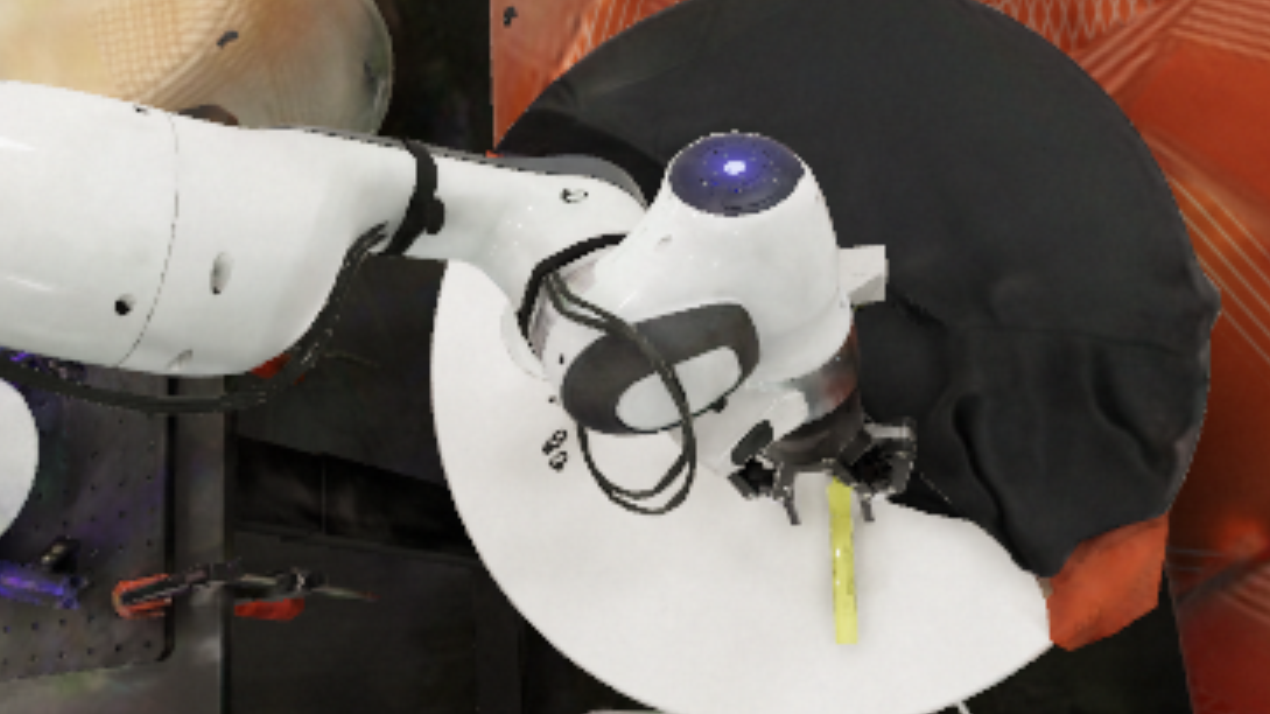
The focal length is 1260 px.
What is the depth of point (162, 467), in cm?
98.6
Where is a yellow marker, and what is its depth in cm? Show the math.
Location: (848, 631)
Edges: (840, 518), (846, 643)
Apparent size = √((846 - 840)² + (643 - 518)²) = 125 px
True size ≈ 8.9 cm
Distance = focal length × true size / apparent size = 1260 × 8.9 / 125 = 89.7 cm
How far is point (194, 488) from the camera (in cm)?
99.0
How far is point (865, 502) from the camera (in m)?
0.893
